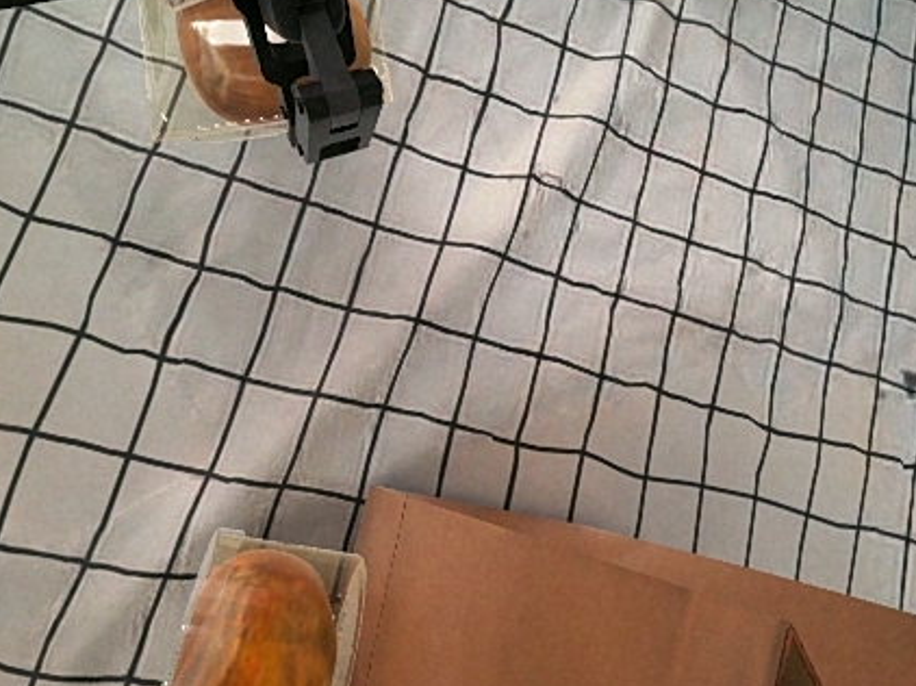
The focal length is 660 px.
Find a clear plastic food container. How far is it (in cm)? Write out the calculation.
Position in the image: (257, 663)
Edges: (215, 624), (358, 648)
Size in pixels = √((358 − 215)² + (648 − 624)²) = 145 px
True size ≈ 5.3 cm
Depth = focal length × true size ÷ size in pixels = 660 × 5.3 ÷ 145 = 24.1 cm
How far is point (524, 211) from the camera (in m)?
0.367
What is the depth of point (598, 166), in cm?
39.1
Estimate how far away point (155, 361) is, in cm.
31.6
